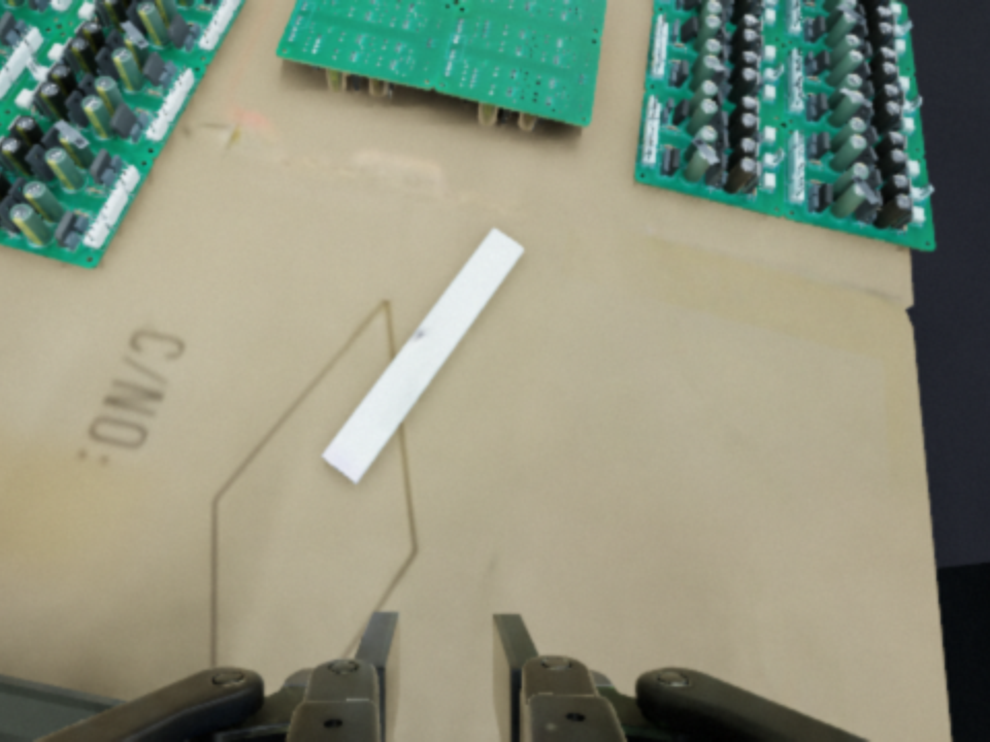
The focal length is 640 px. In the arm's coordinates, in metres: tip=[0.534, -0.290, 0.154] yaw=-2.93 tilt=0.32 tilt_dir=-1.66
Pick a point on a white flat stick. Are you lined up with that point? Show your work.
White flat stick: pixel (438, 328)
Going straight down, the gripper lands at: (416, 647)
Offset right in the picture ≈ 0.009 m
Offset up in the picture ≈ 0.142 m
Picture right, in the arm's axes = (cos(yaw), sin(yaw)) = (cos(-2.93), sin(-2.93)) = (-0.978, -0.210)
Picture up, in the arm's axes = (-sin(yaw), cos(yaw)) = (0.210, -0.978)
Move = offset right × picture right + offset up × picture up = 0.009 × (-0.978, -0.210) + 0.142 × (0.210, -0.978) = (0.021, -0.141) m
Target = tip + move = (0.534, -0.290) + (0.021, -0.141) = (0.555, -0.431) m
Length of the move = √(0.021² + (-0.141)²) = 0.143 m
Lined up (within 0.02 m)? 0.143 ≥ 0.02, so no
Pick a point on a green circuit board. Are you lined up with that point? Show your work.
Green circuit board: pixel (710, 147)
Going straight down, the gripper lands at: (416, 647)
Offset right in the picture ≈ 0.157 m
Offset up in the picture ≈ 0.250 m
Picture right, in the arm's axes = (cos(yaw), sin(yaw)) = (cos(-2.93), sin(-2.93)) = (-0.978, -0.210)
Picture up, in the arm's axes = (-sin(yaw), cos(yaw)) = (0.210, -0.978)
Move = offset right × picture right + offset up × picture up = 0.157 × (-0.978, -0.210) + 0.250 × (0.210, -0.978) = (-0.101, -0.277) m
Target = tip + move = (0.534, -0.290) + (-0.101, -0.277) = (0.433, -0.567) m
Length of the move = √((-0.101)² + (-0.277)²) = 0.295 m
Lined up (within 0.02 m)? 0.295 ≥ 0.02, so no
